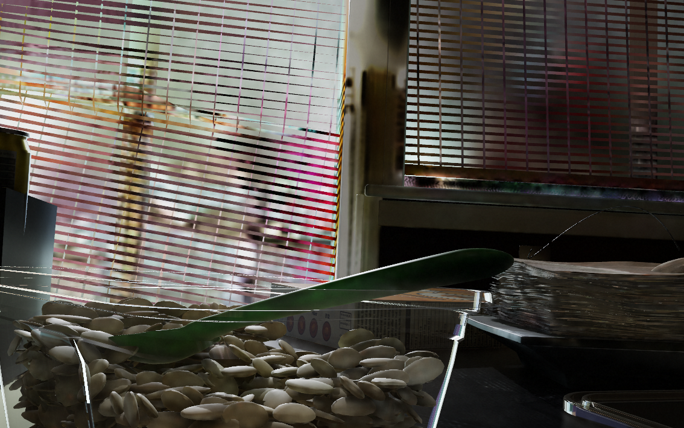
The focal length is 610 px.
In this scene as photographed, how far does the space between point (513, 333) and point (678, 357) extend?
0.103 meters

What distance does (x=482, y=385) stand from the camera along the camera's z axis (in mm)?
419

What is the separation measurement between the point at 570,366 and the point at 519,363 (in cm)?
14.1

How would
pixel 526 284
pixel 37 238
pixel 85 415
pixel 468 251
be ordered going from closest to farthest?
pixel 468 251 < pixel 85 415 < pixel 37 238 < pixel 526 284

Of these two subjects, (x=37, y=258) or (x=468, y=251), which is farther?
(x=37, y=258)

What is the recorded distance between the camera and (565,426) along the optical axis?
0.311 meters

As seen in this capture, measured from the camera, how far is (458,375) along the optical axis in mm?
456

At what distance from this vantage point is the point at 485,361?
53.6 cm

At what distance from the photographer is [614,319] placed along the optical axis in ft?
1.296

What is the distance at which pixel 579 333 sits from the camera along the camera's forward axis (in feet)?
1.280

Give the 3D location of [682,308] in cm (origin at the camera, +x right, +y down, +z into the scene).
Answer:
(22.8, 6.3, 40.4)

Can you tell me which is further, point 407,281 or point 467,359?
point 467,359

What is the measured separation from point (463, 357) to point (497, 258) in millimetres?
435

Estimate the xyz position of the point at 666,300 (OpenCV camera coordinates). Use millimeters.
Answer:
(217, 58, 404)

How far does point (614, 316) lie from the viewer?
1.290 feet

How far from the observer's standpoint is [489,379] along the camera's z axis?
445mm

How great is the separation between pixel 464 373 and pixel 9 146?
1.139 feet

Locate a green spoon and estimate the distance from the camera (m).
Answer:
(470, 261), 0.150 m
